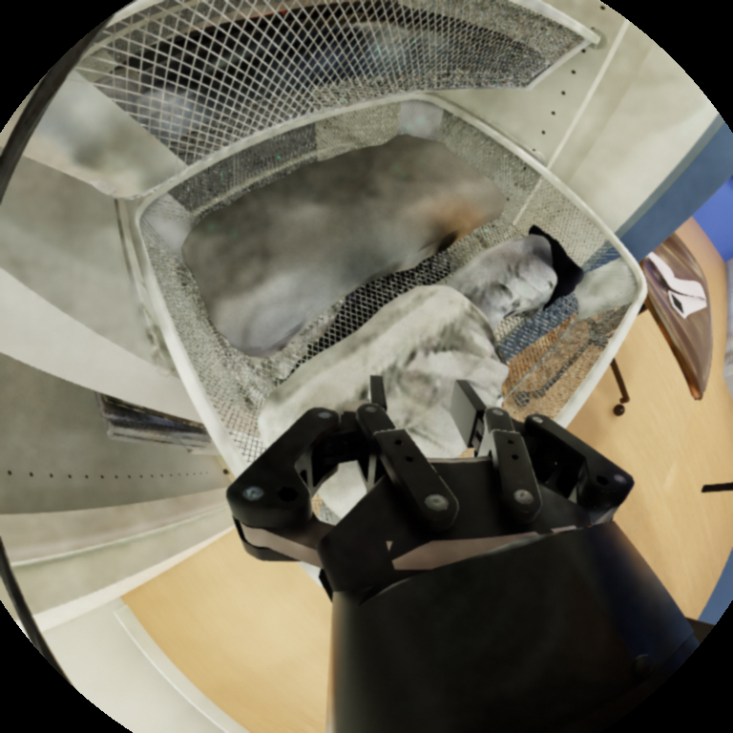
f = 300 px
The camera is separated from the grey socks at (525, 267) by 27 cm.
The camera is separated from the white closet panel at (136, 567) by 20 cm.
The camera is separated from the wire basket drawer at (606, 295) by 28 cm.
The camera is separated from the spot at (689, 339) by 36 cm.
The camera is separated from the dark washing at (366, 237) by 27 cm.
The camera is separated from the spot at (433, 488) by 7 cm.
